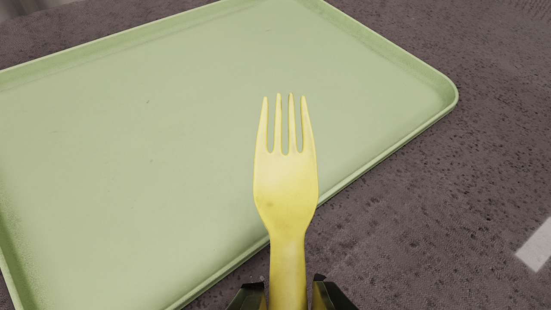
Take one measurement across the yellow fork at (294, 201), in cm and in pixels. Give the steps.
Physical size ≈ 2.4 cm
Edge pixels: (253, 201), (318, 201)
Size in pixels = 318 - 253 = 65 px
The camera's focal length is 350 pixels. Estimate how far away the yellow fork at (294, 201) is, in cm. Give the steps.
Depth = focal length * physical size / size in pixels = 350 * 2.4 / 65 = 12.9 cm
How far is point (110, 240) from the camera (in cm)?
22.8
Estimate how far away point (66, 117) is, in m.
0.292
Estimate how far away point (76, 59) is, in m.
0.334
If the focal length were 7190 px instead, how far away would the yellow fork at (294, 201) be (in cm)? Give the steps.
Depth = focal length * physical size / size in pixels = 7190 * 2.4 / 65 = 265.5 cm
